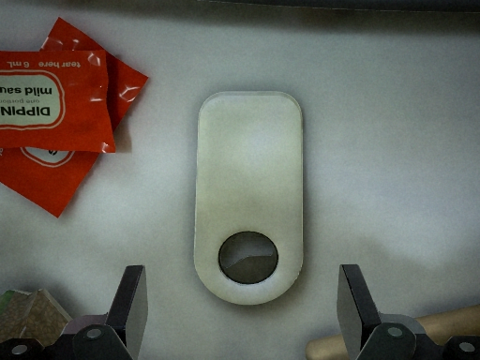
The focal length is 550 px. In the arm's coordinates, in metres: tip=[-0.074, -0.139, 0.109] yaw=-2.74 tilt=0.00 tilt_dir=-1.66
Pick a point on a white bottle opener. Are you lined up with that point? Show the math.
White bottle opener: pixel (262, 143)
Where the gripper would land: (242, 225)
Error right in the image ≈ 0.009 m
Error up in the image ≈ 0.039 m
Image right, in the arm's axes = (cos(yaw), sin(yaw)) = (cos(-2.74), sin(-2.74)) = (-0.920, -0.391)
Image up, in the arm's axes = (-sin(yaw), cos(yaw)) = (0.391, -0.920)
Move = error right * image right + error up * image up = 0.009 * (-0.920, -0.391) + 0.039 * (0.391, -0.920) = (0.007, -0.039) m
Target = tip + move = (-0.074, -0.139) + (0.007, -0.039) = (-0.067, -0.178) m
Distance to move = sqrt(0.007^2 + (-0.039)^2) = 0.040 m
Lined up (within 0.02 m)? 0.040 >= 0.02, so no
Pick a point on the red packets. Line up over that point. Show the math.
Red packets: pixel (31, 94)
Where the gripper would land: (242, 225)
Error right in the image ≈ -0.086 m
Error up in the image ≈ 0.061 m
Image right, in the arm's axes = (cos(yaw), sin(yaw)) = (cos(-2.74), sin(-2.74)) = (-0.920, -0.391)
Image up, in the arm's axes = (-sin(yaw), cos(yaw)) = (0.391, -0.920)
Move = error right * image right + error up * image up = -0.086 * (-0.920, -0.391) + 0.061 * (0.391, -0.920) = (0.103, -0.022) m
Target = tip + move = (-0.074, -0.139) + (0.103, -0.022) = (0.029, -0.161) m
Distance to move = sqrt(0.103^2 + (-0.022)^2) = 0.105 m
Lined up to begin with (within 0.02 m)? 0.105 >= 0.02, so no
